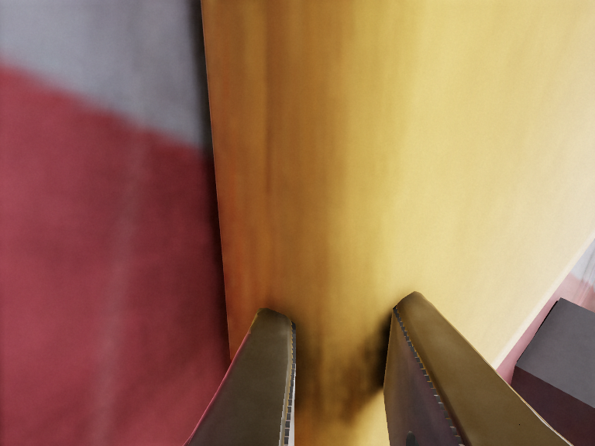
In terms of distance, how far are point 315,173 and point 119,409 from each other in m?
0.045

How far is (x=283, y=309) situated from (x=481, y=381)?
28 mm

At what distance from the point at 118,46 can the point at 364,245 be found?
3.3cm

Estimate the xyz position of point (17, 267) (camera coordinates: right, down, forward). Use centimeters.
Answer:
(-2.9, 0.5, 6.2)

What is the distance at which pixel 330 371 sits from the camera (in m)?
0.080

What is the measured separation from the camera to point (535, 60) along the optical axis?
83 millimetres

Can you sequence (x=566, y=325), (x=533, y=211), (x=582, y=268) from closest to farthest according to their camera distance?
(x=533, y=211) → (x=566, y=325) → (x=582, y=268)

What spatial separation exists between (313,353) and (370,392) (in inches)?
0.52

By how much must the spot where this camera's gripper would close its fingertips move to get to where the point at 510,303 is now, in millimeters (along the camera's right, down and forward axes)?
(39, 2, 40)

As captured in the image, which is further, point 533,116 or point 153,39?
point 533,116

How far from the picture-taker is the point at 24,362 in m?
0.067

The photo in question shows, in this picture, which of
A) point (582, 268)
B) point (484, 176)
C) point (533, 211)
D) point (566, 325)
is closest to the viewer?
point (484, 176)

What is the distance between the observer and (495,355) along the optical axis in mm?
138

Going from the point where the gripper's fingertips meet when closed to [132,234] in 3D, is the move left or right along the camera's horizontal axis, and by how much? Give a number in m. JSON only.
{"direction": "left", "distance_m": 0.026}

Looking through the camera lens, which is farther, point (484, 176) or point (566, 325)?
point (566, 325)

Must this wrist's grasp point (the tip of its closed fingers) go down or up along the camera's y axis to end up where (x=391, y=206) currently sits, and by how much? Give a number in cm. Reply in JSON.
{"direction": "up", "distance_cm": 1.7}

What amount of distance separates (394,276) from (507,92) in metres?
0.029

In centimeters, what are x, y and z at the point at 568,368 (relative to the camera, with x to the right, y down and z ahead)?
(12.9, 6.9, 28.9)

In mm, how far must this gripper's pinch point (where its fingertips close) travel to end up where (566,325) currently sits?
256

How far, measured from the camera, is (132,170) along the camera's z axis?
2.71 inches

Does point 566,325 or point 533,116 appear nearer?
point 533,116

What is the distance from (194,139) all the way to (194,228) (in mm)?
12

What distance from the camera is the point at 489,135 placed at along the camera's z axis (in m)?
0.081

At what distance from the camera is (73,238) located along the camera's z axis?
6.6cm

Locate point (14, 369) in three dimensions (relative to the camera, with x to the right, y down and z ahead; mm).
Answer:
(-31, 16, 67)

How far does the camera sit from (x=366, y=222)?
0.065 meters

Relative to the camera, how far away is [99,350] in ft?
0.248
